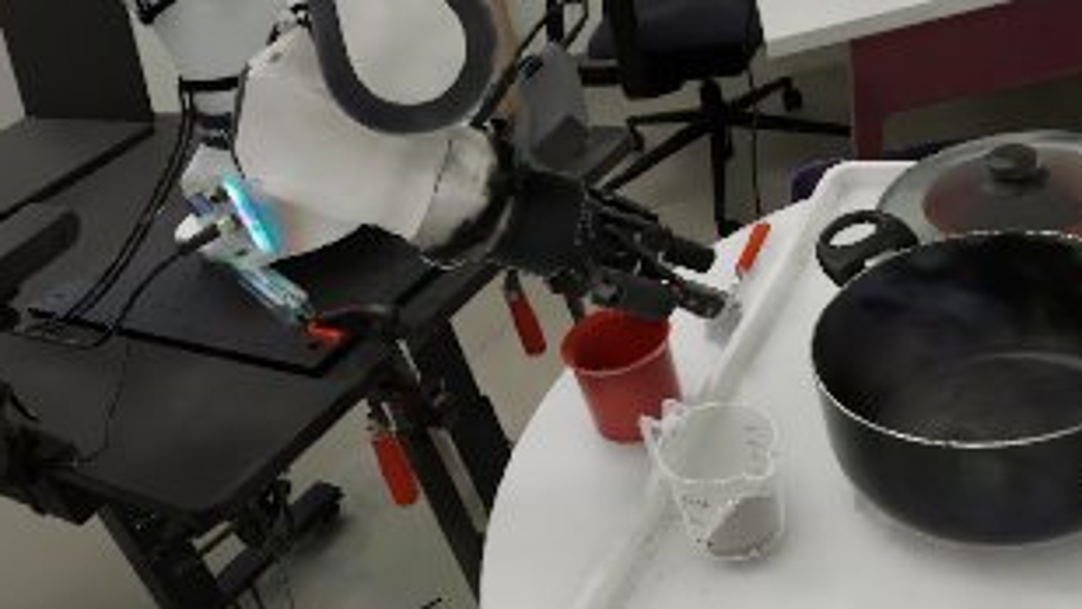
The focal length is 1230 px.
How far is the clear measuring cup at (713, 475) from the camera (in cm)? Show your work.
Real span ≈ 10.6 cm
Opposite edges: (706, 406), (722, 559)
Span in pixels = sqrt((722 - 706)^2 + (559 - 406)^2) = 154 px
Distance = focal length * real span / span in pixels = 1230 * 10.6 / 154 = 84.7 cm
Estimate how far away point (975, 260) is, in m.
0.94
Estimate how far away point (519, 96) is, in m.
0.84
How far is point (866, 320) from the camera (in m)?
0.94
